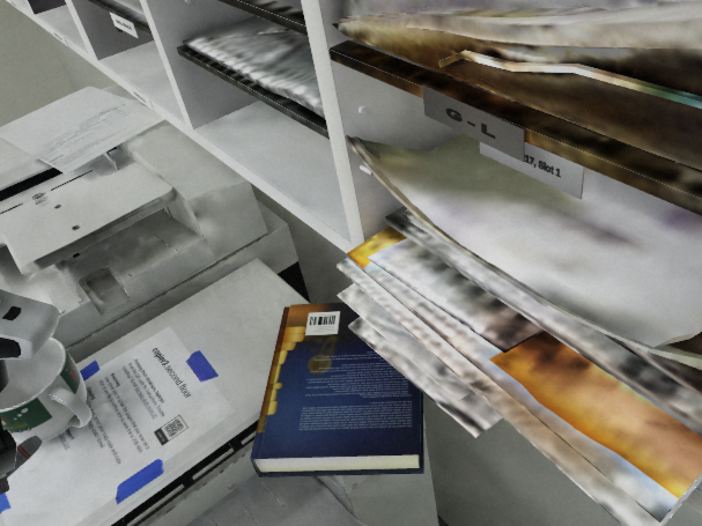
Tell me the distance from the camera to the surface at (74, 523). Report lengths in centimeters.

Looks like 73.9 centimetres.

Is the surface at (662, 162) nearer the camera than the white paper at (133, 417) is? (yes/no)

Yes

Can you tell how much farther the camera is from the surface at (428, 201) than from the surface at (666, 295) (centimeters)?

Something like 4.7 centimetres.

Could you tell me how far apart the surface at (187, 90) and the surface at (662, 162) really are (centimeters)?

I get 42.9 centimetres.

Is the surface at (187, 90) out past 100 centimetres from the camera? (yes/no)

No

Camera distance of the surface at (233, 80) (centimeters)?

44.9 centimetres from the camera.

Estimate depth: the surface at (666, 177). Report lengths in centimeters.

About 18.9 centimetres.

